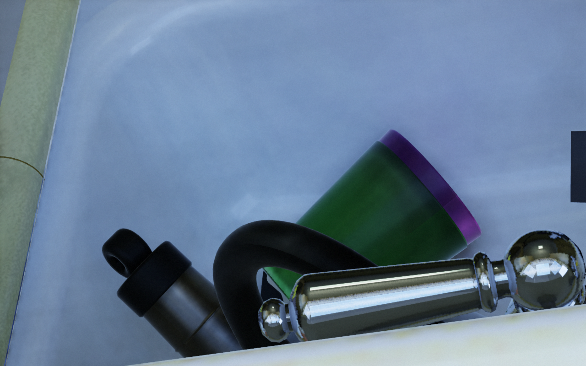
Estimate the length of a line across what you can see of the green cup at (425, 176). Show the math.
Physical size ≈ 7.3 cm
Opposite edges: (387, 131), (477, 237)
Size in pixels = √((477 - 387)² + (237 - 131)²) = 139 px
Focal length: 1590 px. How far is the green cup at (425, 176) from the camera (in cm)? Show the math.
Distance from the camera = focal length · physical size / size in pixels = 1590 · 7.3 / 139 = 83.5 cm
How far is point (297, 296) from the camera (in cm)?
39.2
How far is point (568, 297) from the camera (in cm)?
38.7
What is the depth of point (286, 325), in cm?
39.6
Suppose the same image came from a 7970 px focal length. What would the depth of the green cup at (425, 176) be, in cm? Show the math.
Distance from the camera = focal length · physical size / size in pixels = 7970 · 7.3 / 139 = 418.6 cm
